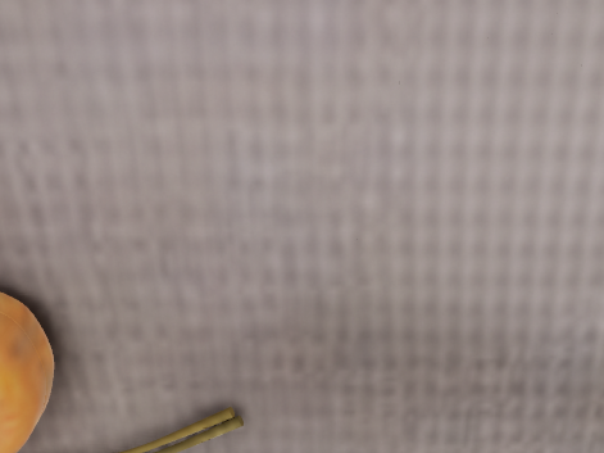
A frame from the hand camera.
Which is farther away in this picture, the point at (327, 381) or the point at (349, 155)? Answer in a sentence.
The point at (327, 381) is farther.
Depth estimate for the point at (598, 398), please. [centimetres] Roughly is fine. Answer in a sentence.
It's 26 cm away.
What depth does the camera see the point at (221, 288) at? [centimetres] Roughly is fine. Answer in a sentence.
The depth is 25 cm.
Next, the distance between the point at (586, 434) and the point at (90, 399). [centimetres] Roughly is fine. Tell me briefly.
Close to 19 cm.
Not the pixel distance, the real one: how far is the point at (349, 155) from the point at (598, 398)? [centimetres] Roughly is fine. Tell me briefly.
Estimated: 13 cm.
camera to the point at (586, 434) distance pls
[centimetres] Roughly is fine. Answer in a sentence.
It's about 27 cm away.
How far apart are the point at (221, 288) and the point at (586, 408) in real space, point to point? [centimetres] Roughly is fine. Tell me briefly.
About 14 cm.
